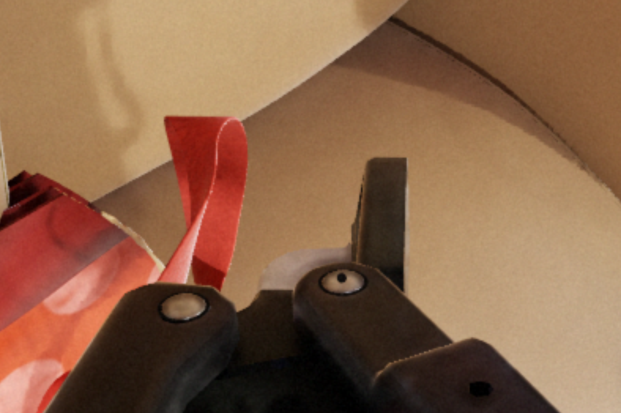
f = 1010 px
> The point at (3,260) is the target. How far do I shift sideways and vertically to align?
left by 114 millimetres, then down by 23 millimetres
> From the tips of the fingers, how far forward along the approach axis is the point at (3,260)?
15 millimetres
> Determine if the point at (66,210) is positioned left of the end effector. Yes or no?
yes
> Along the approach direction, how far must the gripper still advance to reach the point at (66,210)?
25 millimetres
